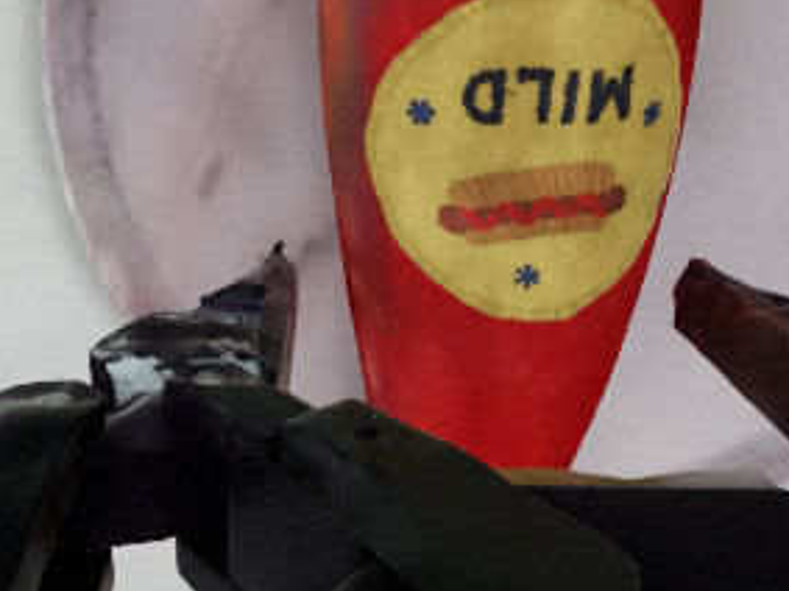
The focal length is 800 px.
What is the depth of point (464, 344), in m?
0.160
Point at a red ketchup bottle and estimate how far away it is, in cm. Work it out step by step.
Position in the image: (480, 185)
Endpoints: (320, 98), (687, 98)
Size in pixels = 687 − 320 = 367 px
Physical size ≈ 7.0 cm
Distance = focal length × physical size / size in pixels = 800 × 7.0 / 367 = 15.3 cm
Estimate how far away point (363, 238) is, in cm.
16.7
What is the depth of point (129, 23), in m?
0.212
